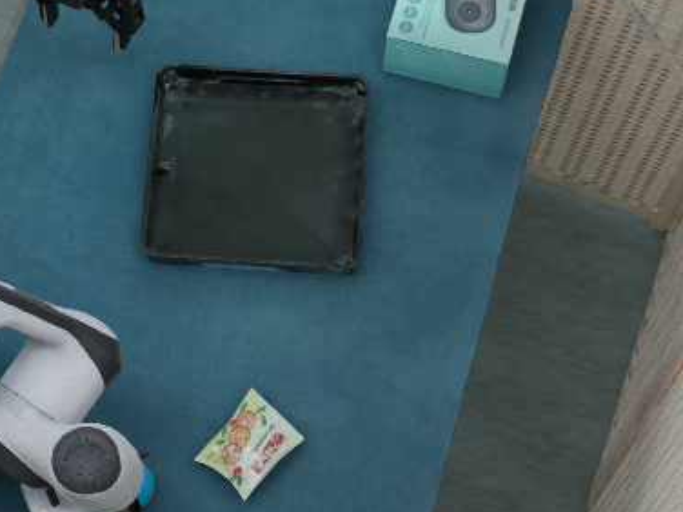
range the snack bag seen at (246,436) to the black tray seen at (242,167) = 0.38 m
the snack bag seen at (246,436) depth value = 2.23 m
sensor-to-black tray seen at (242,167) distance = 2.40 m
